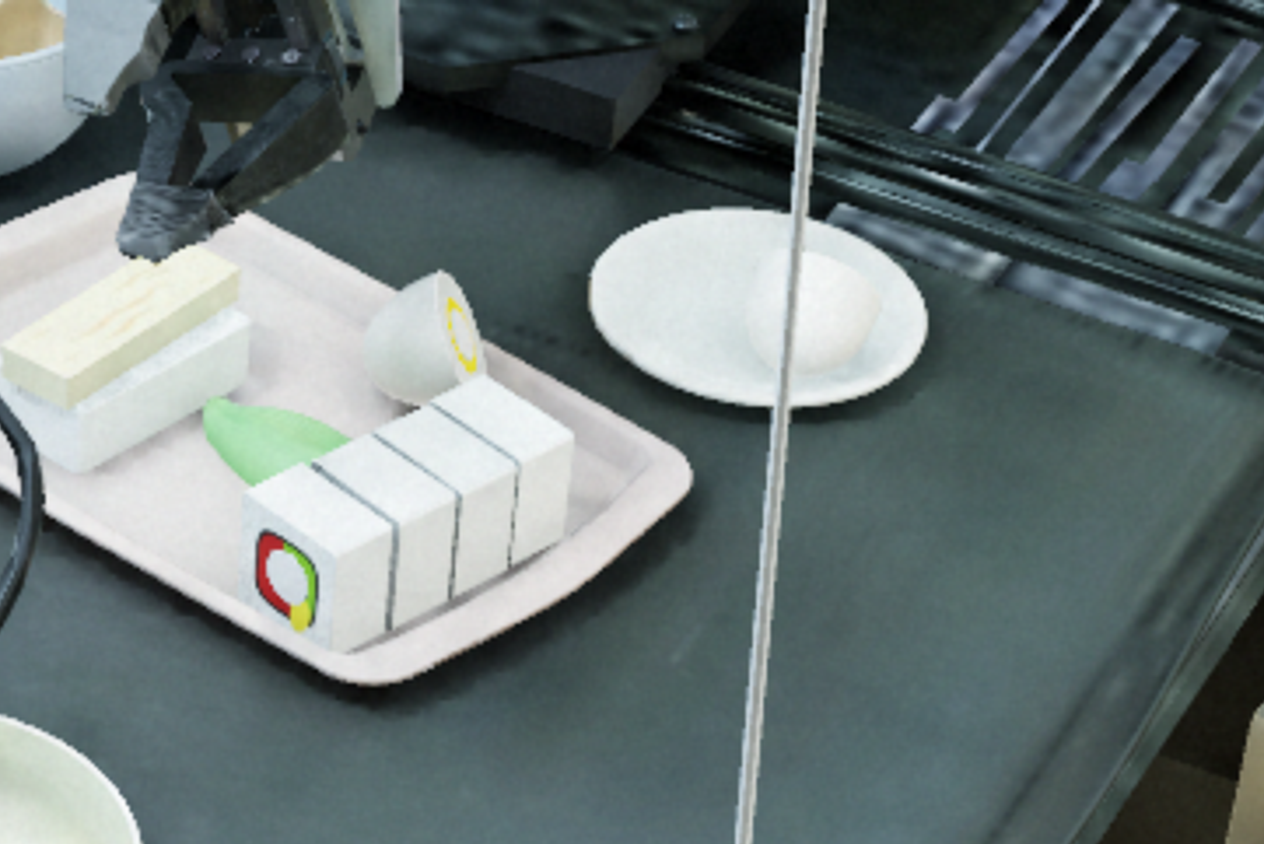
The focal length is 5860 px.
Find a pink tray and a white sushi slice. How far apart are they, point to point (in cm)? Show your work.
Pink tray: at (635, 478), depth ≈ 164.7 cm
White sushi slice: at (386, 495), depth ≈ 157.8 cm
Gap in the image plane ≈ 6.7 cm
Depth gap = 164.7 - 157.8 = 6.9 cm
Total distance = √(gap in the image plane² + depth gap²) = √(6.7² + 6.9²) = 9.6 cm
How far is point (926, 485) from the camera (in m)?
1.676
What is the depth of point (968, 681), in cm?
160.5
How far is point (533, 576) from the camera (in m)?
1.603
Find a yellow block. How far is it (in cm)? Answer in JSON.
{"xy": [166, 309], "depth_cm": 164.3}
